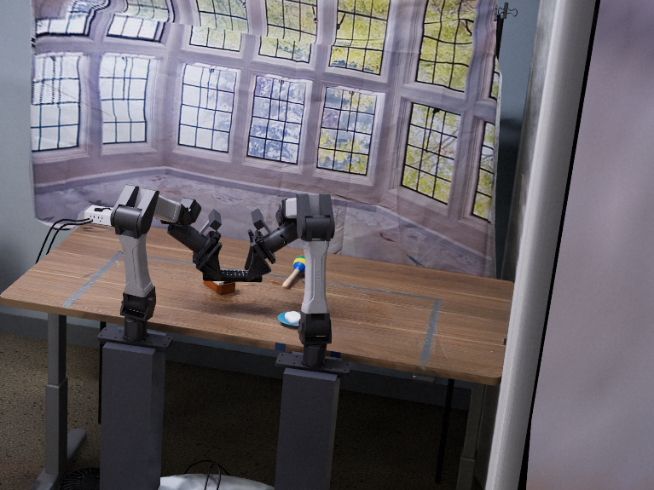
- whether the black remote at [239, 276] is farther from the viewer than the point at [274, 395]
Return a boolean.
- false
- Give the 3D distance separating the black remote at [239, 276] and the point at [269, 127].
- 0.65 meters
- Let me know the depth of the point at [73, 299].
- 3.59 meters
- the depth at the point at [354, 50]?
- 3.88 meters
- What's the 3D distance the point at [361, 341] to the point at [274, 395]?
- 1.52 meters
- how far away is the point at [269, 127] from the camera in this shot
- 3.99 meters
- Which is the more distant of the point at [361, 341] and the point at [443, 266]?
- the point at [443, 266]
